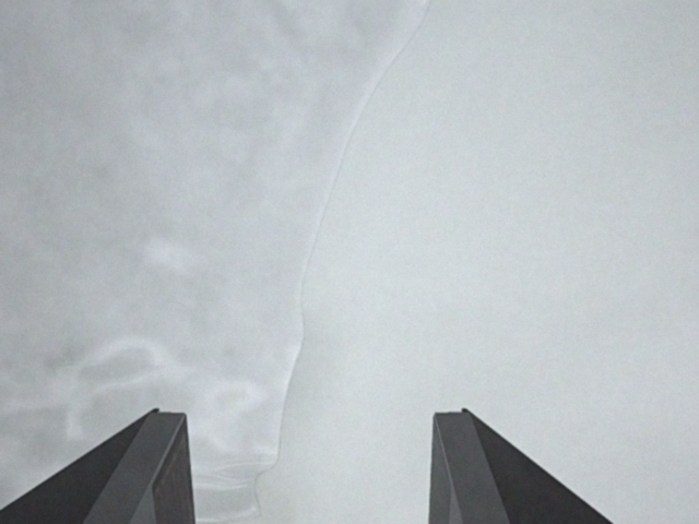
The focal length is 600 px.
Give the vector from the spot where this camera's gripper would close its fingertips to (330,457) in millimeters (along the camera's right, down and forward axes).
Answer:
(0, 31, 103)

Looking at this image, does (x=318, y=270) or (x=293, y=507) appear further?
(x=293, y=507)

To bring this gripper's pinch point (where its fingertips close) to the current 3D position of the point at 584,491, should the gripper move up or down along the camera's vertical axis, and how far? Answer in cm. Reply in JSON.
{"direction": "down", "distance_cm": 7.2}

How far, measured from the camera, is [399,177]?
0.170m

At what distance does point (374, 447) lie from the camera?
8.58 inches

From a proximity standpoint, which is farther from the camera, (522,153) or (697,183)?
(697,183)

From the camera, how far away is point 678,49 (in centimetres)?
18.7

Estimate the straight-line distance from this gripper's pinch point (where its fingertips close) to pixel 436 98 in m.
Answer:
0.104

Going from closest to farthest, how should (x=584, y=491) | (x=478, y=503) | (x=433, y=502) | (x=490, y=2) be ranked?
(x=478, y=503)
(x=433, y=502)
(x=490, y=2)
(x=584, y=491)

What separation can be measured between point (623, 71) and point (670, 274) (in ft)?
0.307

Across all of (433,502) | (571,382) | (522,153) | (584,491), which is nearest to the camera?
(433,502)

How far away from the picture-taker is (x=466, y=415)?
10.2cm

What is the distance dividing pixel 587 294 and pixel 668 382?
8.6 cm

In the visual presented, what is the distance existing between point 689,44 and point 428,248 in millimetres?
104

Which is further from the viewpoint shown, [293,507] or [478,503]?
[293,507]

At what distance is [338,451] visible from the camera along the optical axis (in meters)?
0.212

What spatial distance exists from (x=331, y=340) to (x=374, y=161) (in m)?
0.058

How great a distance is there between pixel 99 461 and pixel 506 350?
16.2cm

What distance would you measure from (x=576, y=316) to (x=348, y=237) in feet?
0.344

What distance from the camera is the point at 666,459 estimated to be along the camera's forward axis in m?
0.305

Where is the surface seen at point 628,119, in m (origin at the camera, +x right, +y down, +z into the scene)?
(0.089, -0.046, 0.192)

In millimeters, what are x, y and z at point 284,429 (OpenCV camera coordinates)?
(-21, 55, 198)

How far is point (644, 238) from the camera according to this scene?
0.727ft

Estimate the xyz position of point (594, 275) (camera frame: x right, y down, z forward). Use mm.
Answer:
(90, 5, 220)

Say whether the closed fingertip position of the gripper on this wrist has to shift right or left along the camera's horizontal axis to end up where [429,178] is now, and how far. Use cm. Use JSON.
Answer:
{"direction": "right", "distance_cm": 3.0}

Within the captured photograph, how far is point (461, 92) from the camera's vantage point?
165mm

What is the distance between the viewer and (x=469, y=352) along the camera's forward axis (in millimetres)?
214
